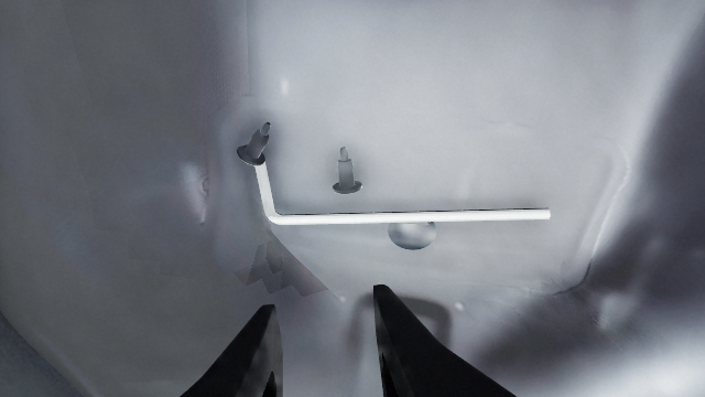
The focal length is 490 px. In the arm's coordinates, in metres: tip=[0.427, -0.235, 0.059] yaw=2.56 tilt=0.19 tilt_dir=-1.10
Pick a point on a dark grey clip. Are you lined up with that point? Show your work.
Dark grey clip: at (346, 164)
Spot straight below the gripper: (359, 176)
Gap right in the image ~ -0.004 m
Gap up in the image ~ 0.008 m
Image right, in the arm's axes = (cos(yaw), sin(yaw)) = (cos(2.56), sin(2.56)) = (-0.836, 0.549)
Image up, in the arm's axes = (-sin(yaw), cos(yaw)) = (-0.549, -0.836)
Move = gap right * image right + gap up * image up = -0.004 * (-0.836, 0.549) + 0.008 * (-0.549, -0.836) = (-0.001, -0.009) m
Goal = tip + move = (0.427, -0.235) + (-0.001, -0.009) = (0.426, -0.244) m
Distance to move = sqrt((-0.001)**2 + (-0.009)**2) = 0.009 m
Lined up (within 0.02 m)? 0.009 < 0.02, so yes
